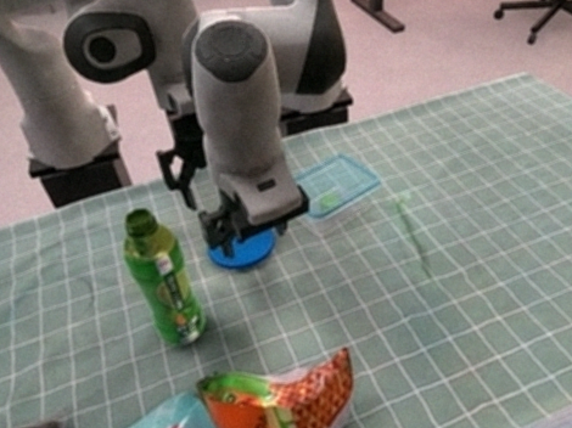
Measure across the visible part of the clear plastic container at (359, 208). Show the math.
Actual size ≈ 11.6 cm
Opposite edges: (306, 227), (370, 205)
Size in the image = √((370 − 306)² + (227 − 205)²) = 68 px
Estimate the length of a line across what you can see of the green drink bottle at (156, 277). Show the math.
Actual size ≈ 5.9 cm
Opposite edges: (137, 286), (184, 266)
Size in the image = √((184 − 137)² + (286 − 266)²) = 51 px
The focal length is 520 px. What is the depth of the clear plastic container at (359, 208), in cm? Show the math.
Distance = focal length × actual size / size in the image = 520 × 11.6 / 68 = 88.7 cm
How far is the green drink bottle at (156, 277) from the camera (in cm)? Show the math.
Distance = focal length × actual size / size in the image = 520 × 5.9 / 51 = 60.2 cm
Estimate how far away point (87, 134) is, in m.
1.00
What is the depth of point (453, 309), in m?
0.71
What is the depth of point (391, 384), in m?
0.63
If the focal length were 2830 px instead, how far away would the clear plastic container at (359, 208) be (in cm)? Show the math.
Distance = focal length × actual size / size in the image = 2830 × 11.6 / 68 = 482.8 cm
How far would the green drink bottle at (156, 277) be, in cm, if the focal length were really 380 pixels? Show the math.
Distance = focal length × actual size / size in the image = 380 × 5.9 / 51 = 44.0 cm
